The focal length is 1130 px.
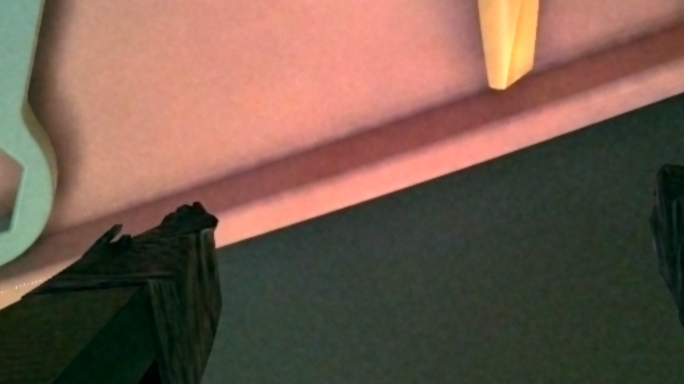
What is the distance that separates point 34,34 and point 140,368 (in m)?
0.11

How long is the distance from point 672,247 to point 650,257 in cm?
10.9

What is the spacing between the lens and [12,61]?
0.21m

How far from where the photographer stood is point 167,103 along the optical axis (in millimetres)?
232

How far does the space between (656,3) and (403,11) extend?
5.1 centimetres

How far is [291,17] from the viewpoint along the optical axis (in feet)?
0.74

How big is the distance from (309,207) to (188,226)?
85mm

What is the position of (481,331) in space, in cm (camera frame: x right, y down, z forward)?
(3.1, 3.1, 25.0)

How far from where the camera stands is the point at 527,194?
24.0cm

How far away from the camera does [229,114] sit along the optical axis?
23.2 centimetres

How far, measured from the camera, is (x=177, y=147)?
0.770 ft

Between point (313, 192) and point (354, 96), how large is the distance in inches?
0.86

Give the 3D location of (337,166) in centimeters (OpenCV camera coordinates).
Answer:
(-0.1, -0.5, 22.7)

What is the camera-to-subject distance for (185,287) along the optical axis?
12.9 centimetres

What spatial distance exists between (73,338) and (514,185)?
14.9cm

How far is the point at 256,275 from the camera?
246mm

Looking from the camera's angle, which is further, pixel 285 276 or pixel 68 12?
pixel 285 276

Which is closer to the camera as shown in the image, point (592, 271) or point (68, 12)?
point (68, 12)

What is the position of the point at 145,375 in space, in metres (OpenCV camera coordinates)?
(-0.023, 0.021, 0.131)

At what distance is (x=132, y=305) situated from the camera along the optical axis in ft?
0.38
